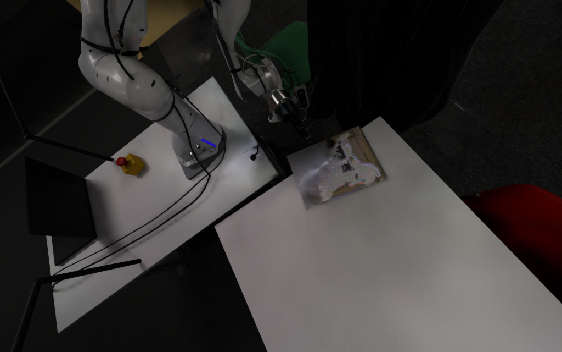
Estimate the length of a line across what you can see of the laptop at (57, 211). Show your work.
Physical size ≈ 42.9 cm
Edges: (48, 165), (67, 259)
Size in pixels = √((67 − 48)² + (259 − 165)²) = 96 px
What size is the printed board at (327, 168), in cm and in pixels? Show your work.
Physical size ≈ 28.7 cm
Edges: (296, 181), (373, 152)
Size in pixels = √((373 − 296)² + (181 − 152)²) = 82 px
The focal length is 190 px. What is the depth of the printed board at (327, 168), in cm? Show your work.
Distance from the camera = focal length × physical size / size in pixels = 190 × 28.7 / 82 = 66.5 cm
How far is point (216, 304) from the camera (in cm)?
138.4
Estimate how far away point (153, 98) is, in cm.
42.8
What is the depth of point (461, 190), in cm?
116.3
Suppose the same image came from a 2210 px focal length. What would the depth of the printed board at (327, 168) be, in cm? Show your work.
Distance from the camera = focal length × physical size / size in pixels = 2210 × 28.7 / 82 = 773.5 cm
